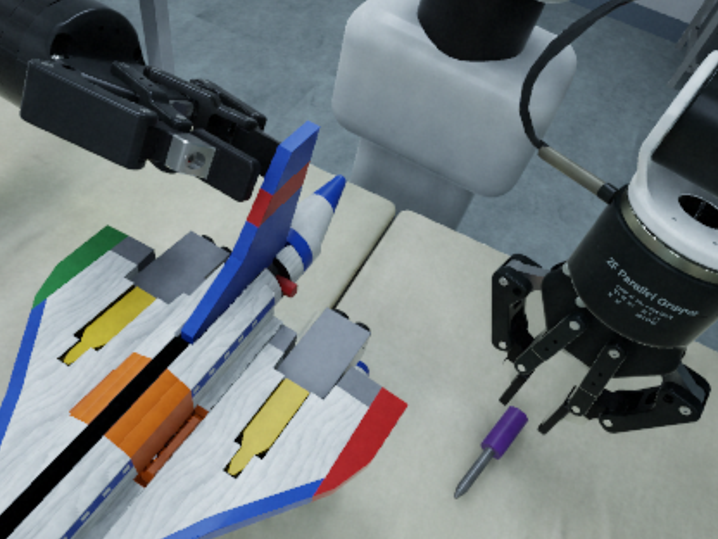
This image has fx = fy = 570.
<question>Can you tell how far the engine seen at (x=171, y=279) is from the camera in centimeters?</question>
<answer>35.2 centimeters</answer>
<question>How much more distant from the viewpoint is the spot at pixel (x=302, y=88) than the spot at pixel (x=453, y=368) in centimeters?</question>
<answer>169.4 centimeters</answer>
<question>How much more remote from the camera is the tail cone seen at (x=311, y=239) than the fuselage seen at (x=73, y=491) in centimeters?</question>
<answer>11.0 centimeters</answer>
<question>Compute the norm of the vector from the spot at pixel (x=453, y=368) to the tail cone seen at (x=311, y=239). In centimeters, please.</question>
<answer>18.6 centimeters</answer>
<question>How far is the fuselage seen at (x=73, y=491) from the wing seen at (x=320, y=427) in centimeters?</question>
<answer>11.9 centimeters</answer>
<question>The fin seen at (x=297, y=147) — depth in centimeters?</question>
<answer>28.3 centimeters</answer>
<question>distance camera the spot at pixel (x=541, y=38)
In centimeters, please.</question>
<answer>64.0 centimeters</answer>
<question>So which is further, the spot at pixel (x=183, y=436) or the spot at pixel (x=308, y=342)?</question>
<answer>The spot at pixel (x=308, y=342)</answer>
